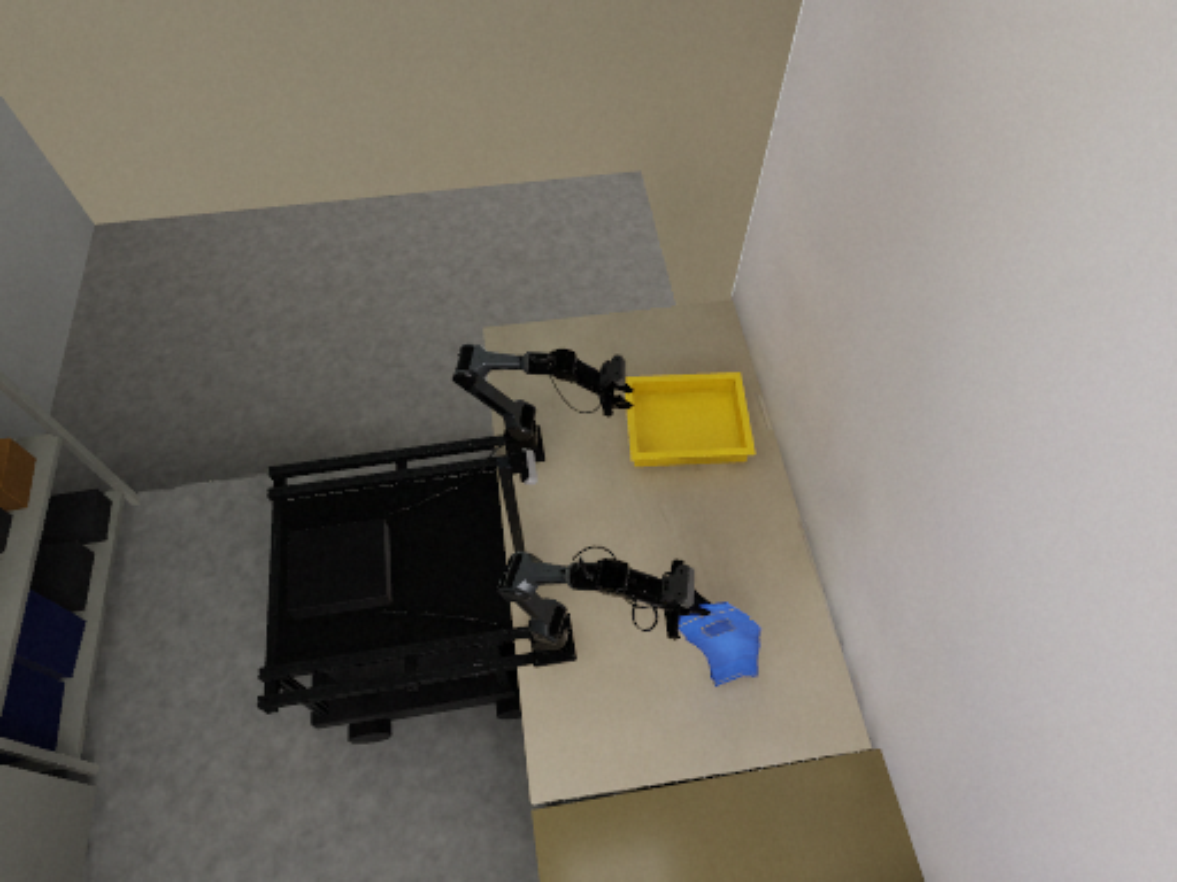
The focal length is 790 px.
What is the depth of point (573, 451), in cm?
237.0
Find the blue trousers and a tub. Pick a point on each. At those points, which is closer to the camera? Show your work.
Blue trousers: pixel (736, 639), depth ≈ 179.7 cm
Tub: pixel (688, 405), depth ≈ 245.0 cm
Compare the depths: 179.7 < 245.0
Answer: blue trousers
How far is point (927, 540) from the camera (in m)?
1.575
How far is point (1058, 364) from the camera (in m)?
1.128
